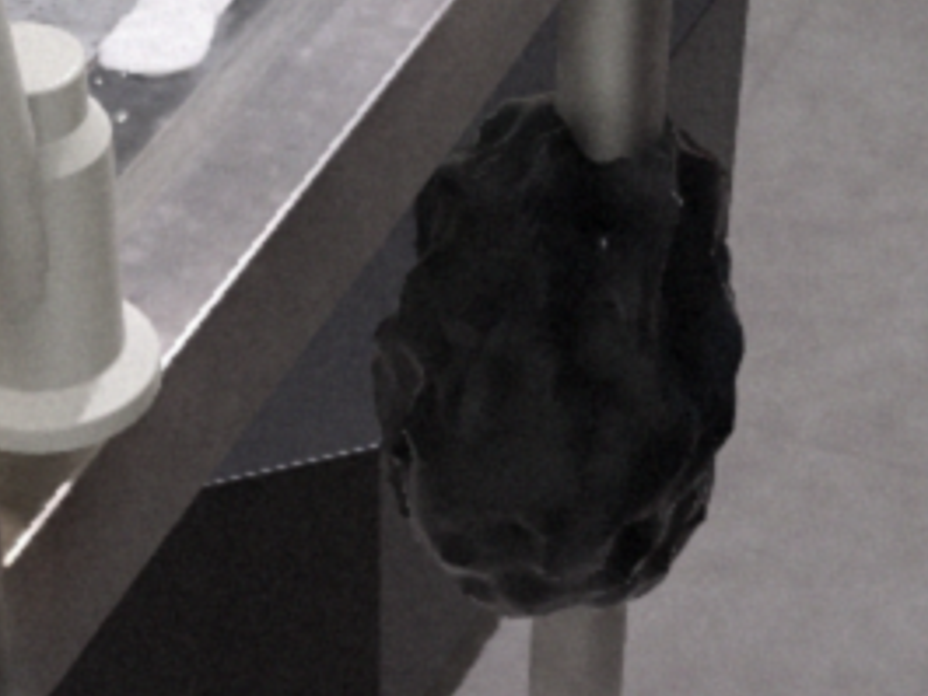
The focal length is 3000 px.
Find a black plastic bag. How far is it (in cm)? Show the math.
Pixel: (541, 281)
Opposite edges: (380, 321), (734, 399)
Apparent size = sqrt((734 - 380)^2 + (399 - 321)^2) = 362 px
True size ≈ 12.8 cm
Distance from the camera = focal length * true size / apparent size = 3000 * 12.8 / 362 = 106.1 cm
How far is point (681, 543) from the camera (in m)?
1.12
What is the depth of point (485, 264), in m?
1.02
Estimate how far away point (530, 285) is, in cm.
101.4
